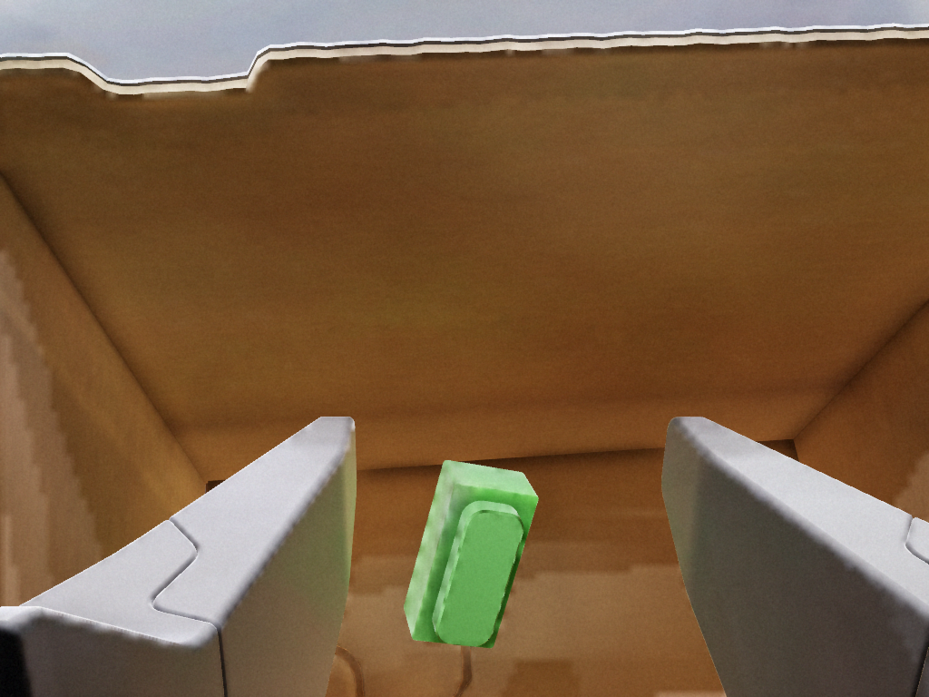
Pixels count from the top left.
[request] What tool-frame translation puts the tip on the green toy brick in meters? Answer in JSON. Positive means right and down and forward.
[reply] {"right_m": -0.001, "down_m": 0.029, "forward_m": 0.035}
[request] What planar move lines the claw up with the spot at (921, 37), no forward motion in meters? Answer in JSON. Count right and down as positive.
[reply] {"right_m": 0.062, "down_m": -0.047}
[request] How far up or down in the gripper frame must the TCP shift to be aligned with the spot at (375, 183) in meters? Answer in JSON. Positive means down.
[reply] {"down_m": -0.024}
[request] lateral/vertical alignment correction for the spot at (851, 89)
In meters, please. Answer in JSON. Positive means right and down.
[reply] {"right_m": 0.056, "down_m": -0.039}
[request] Which way is the spot at (375, 183) from the fingertips, left or right, and how far in meters? Answer in JSON. Count right as positive.
[reply] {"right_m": -0.019}
[request] Measured only along the gripper's pointing direction, how far away from the fingertips is the spot at (375, 183) in meters? Answer in JSON.
[reply] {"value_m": 0.052}
